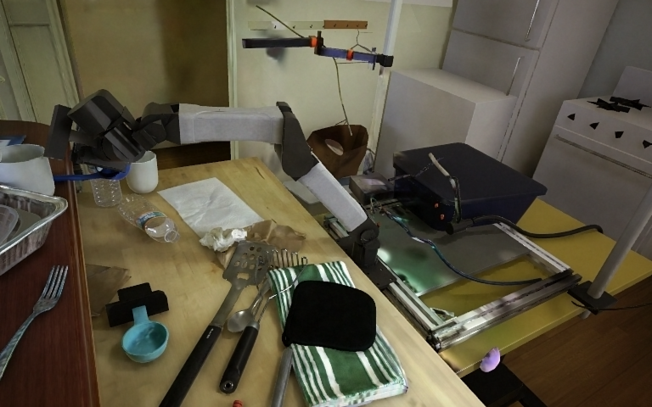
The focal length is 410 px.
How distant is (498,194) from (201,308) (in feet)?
2.74

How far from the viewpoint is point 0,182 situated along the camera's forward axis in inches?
27.24

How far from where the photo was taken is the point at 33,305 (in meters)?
0.55

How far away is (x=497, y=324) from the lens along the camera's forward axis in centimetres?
91.8

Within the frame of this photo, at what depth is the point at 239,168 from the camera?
1289 mm

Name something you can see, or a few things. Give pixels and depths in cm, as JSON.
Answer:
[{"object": "white paper towel", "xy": [196, 207], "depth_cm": 107.2}, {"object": "kitchen utensil", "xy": [241, 357], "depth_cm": 66.8}, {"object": "green striped towel", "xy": [340, 368], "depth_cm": 67.2}, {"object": "black pot holder", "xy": [354, 319], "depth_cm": 75.8}, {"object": "slotted turner", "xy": [181, 387], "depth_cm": 60.7}]

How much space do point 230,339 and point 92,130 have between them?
42.5cm

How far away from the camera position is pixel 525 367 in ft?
6.12

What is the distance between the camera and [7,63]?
1849 mm

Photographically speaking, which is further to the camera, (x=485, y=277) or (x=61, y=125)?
(x=485, y=277)

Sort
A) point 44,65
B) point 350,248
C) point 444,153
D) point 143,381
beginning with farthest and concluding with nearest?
1. point 44,65
2. point 444,153
3. point 350,248
4. point 143,381

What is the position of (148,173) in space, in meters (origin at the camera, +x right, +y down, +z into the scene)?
(-0.470, -0.080, 1.071)

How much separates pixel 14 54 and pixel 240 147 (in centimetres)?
123.7

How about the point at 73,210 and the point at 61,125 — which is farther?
the point at 73,210

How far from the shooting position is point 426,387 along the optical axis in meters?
0.68

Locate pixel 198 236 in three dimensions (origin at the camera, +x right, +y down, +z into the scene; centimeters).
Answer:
(-30.6, 8.0, 96.9)

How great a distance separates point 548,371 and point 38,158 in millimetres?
2087

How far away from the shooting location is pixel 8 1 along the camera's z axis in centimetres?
176.2
